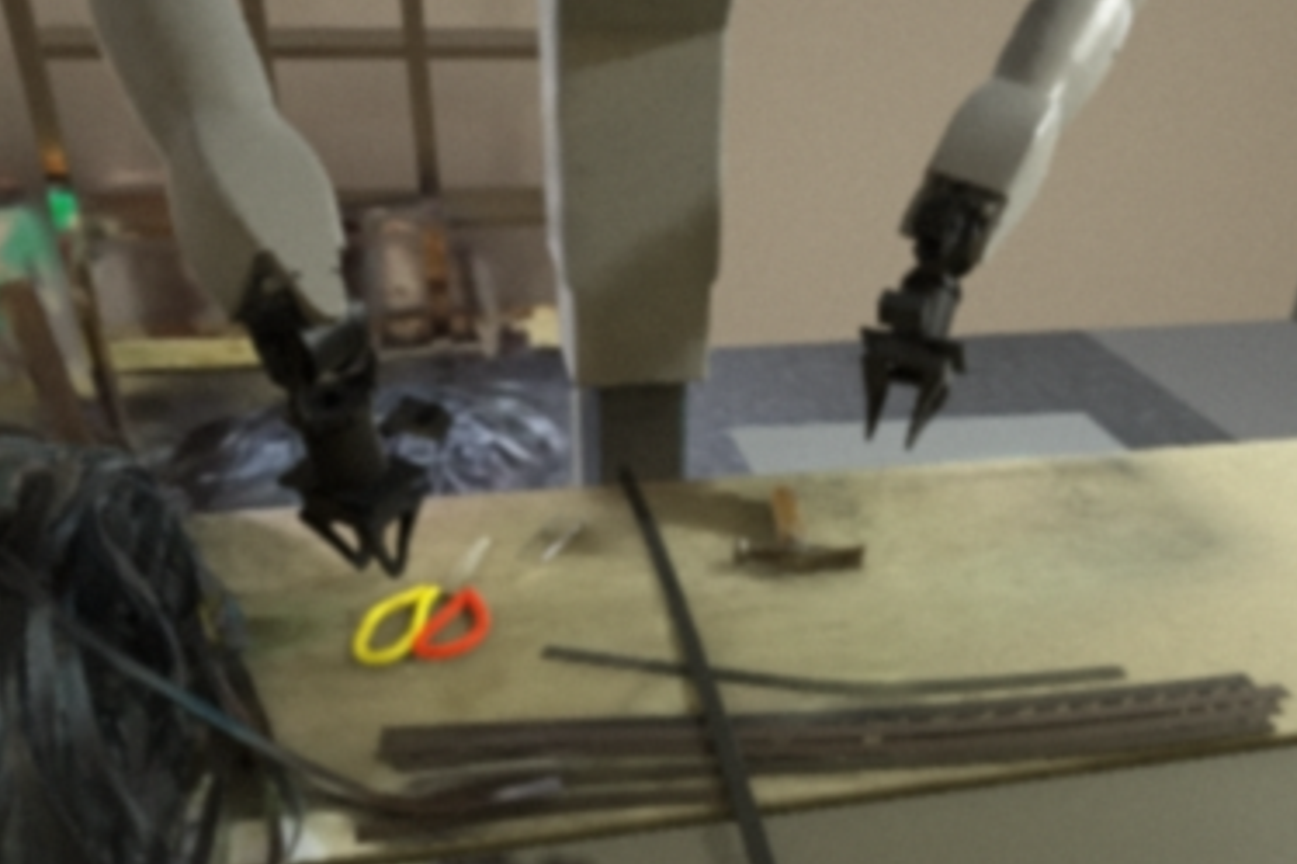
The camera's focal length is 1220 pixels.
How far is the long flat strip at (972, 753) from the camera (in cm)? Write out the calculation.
Physical size ≈ 42.1 cm
Opposite edges: (745, 772), (1276, 728)
Apparent size = √((1276 − 745)² + (772 − 728)²) = 533 px
Depth = focal length × physical size / apparent size = 1220 × 42.1 / 533 = 96.4 cm
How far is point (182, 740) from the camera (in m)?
0.894
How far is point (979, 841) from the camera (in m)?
0.859
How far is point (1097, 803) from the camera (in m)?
0.898
